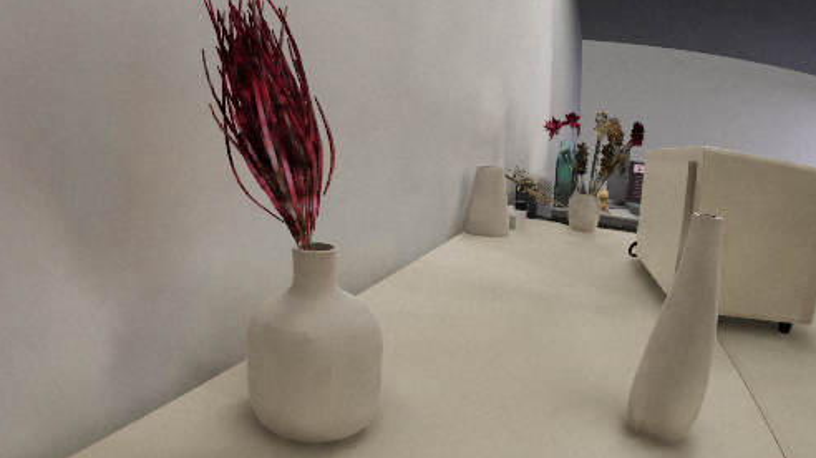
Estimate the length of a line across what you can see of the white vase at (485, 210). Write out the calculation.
Actual size ≈ 12.6 cm
Edges: (485, 166), (485, 236)
Size in pixels = 236 - 166 = 70 px
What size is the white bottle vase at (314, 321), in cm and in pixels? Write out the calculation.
Actual size ≈ 10.6 cm
Edges: (314, 242), (314, 442)
Size in pixels = 442 - 242 = 200 px
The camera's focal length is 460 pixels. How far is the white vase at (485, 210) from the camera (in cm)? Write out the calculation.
Distance from the camera = focal length * actual size / size in pixels = 460 * 12.6 / 70 = 82.8 cm
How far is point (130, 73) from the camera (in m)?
0.22
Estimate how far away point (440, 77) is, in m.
0.65
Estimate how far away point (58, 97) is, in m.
0.18
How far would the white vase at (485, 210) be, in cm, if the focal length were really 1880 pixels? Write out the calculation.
Distance from the camera = focal length * actual size / size in pixels = 1880 * 12.6 / 70 = 338.4 cm
